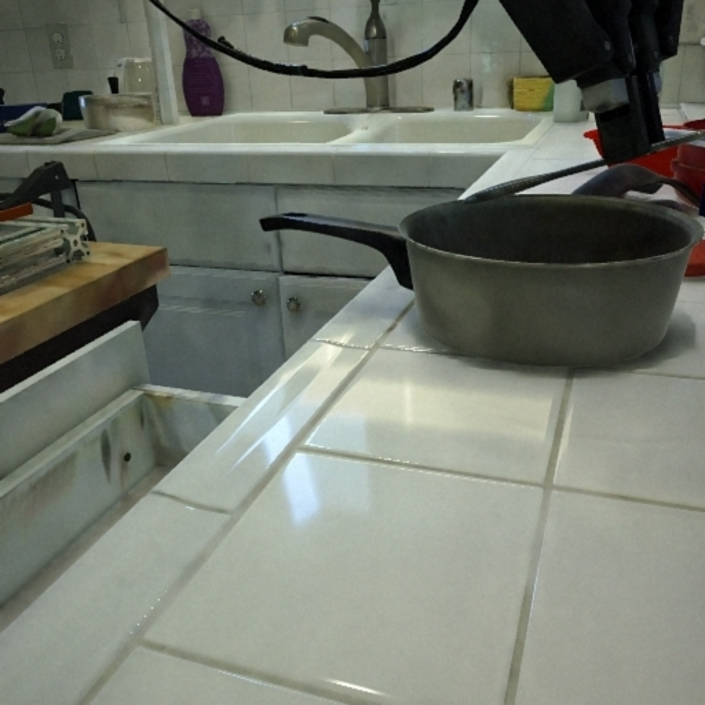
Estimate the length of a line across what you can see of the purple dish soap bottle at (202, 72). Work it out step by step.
Physical size ≈ 10.2 cm
Edge pixels: (181, 72), (221, 72)
Size in the image = 221 - 181 = 40 px
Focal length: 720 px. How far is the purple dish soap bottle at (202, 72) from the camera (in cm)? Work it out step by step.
Distance from the camera = focal length × physical size / size in the image = 720 × 10.2 / 40 = 183.6 cm
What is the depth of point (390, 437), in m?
0.307
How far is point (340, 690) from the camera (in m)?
0.188
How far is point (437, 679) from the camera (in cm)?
18.9
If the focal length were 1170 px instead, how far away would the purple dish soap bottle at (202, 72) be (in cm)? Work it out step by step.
Distance from the camera = focal length × physical size / size in the image = 1170 × 10.2 / 40 = 298.4 cm
